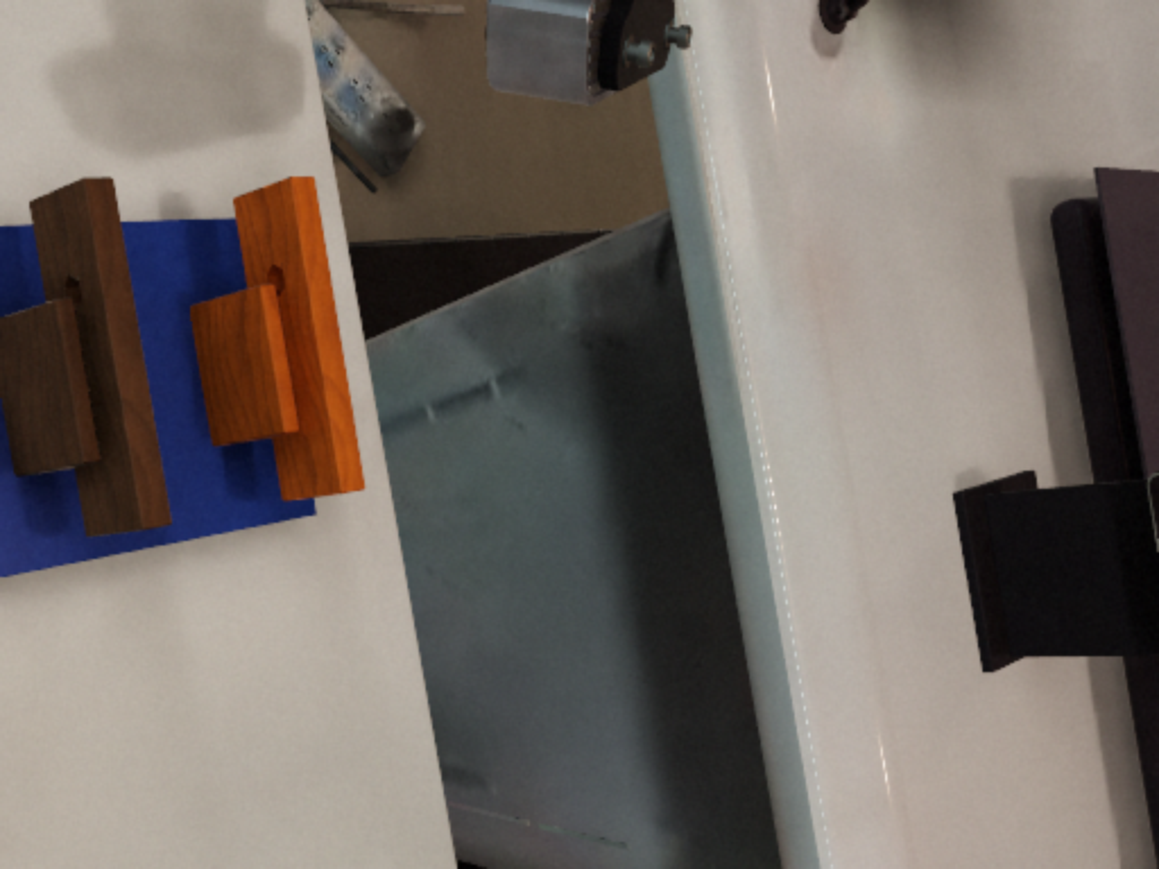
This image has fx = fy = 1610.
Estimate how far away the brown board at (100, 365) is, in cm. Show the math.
True size ~ 8.0 cm
Opposite edges: (70, 183), (129, 531)
Apparent size = sqrt((129 - 70)**2 + (531 - 183)**2) = 353 px
Depth = focal length * true size / apparent size = 1610 * 8.0 / 353 = 36.5 cm
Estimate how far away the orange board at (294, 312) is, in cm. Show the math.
True size ~ 7.9 cm
Opposite edges: (273, 183), (324, 495)
Apparent size = sqrt((324 - 273)**2 + (495 - 183)**2) = 316 px
Depth = focal length * true size / apparent size = 1610 * 7.9 / 316 = 40.2 cm
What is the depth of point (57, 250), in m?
0.370
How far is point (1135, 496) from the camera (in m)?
0.662
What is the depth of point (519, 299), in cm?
89.5
